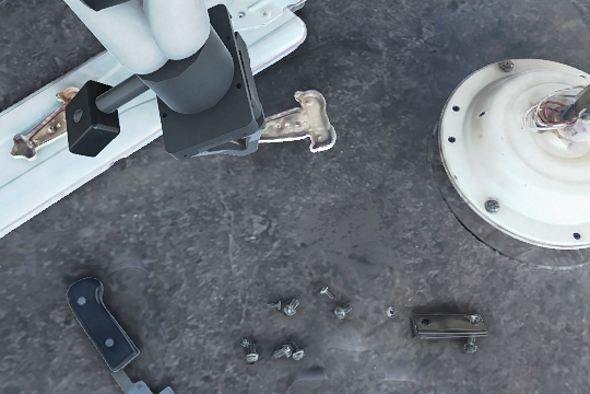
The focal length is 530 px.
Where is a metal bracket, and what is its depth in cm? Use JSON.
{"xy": [292, 126], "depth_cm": 46.2}
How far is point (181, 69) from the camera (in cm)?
31.8
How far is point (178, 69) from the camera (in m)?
0.32
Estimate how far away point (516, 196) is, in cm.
44.7
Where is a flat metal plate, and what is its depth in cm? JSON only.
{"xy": [470, 326], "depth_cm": 45.9}
